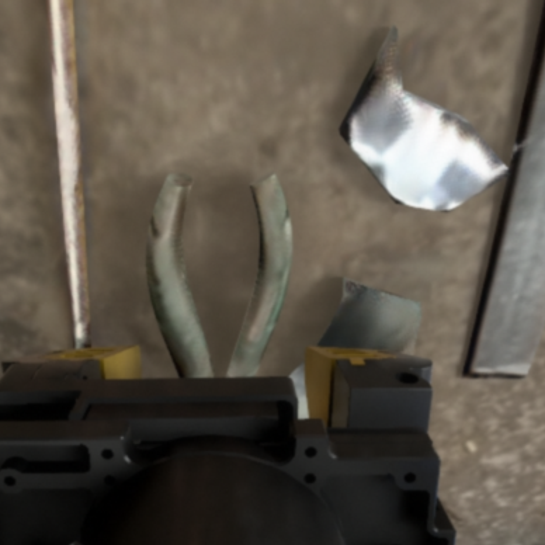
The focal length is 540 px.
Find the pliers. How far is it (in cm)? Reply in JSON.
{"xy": [187, 364], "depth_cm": 21.8}
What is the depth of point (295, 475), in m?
0.108
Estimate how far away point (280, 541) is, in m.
0.088
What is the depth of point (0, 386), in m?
0.122
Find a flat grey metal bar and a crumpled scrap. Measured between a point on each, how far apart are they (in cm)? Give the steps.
Flat grey metal bar: pixel (544, 163), depth ≈ 19.3 cm
Crumpled scrap: pixel (445, 160), depth ≈ 18.5 cm
Offset in the image plane ≈ 3.8 cm
Depth offset = 19.3 − 18.5 = 0.8 cm
Total distance = √(offset in the image plane² + depth offset²) = √(3.8² + 0.8²) = 3.9 cm
